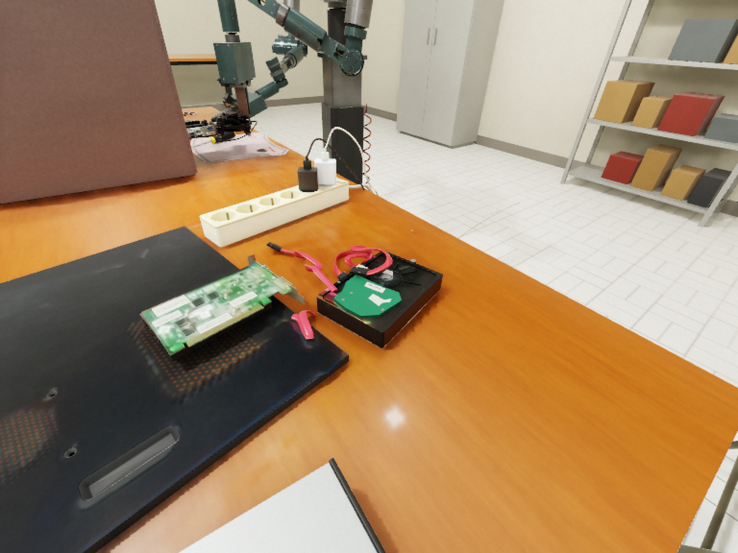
Query: I'd like the distance from the camera to the white power strip at column 225, row 228.
A. 550mm
B. 281mm
Result: A
Query: I'd like the distance from the camera to the red sata cable at column 314, row 268.
A. 241mm
B. 131mm
C. 445mm
Result: C
Query: I'd like the distance from the camera to the black phone charger at column 311, row 180.
A. 361mm
B. 655mm
Result: B
Query: I'd like the distance from the camera to the green expansion card at column 168, row 320.
A. 370mm
B. 194mm
Result: A
Query: I'd like the distance from the camera to the point at column 473, row 208.
A. 2558mm
B. 4392mm
Result: A
Query: I'd like the distance from the camera to the point at column 197, row 416.
A. 924mm
B. 531mm
C. 305mm
Result: C
Query: the depth at the point at column 81, row 504?
A. 151mm
B. 247mm
Result: B
Query: which is nearer, the point at column 473, row 390 or the point at column 280, row 552
A. the point at column 280, row 552
B. the point at column 473, row 390
Result: A
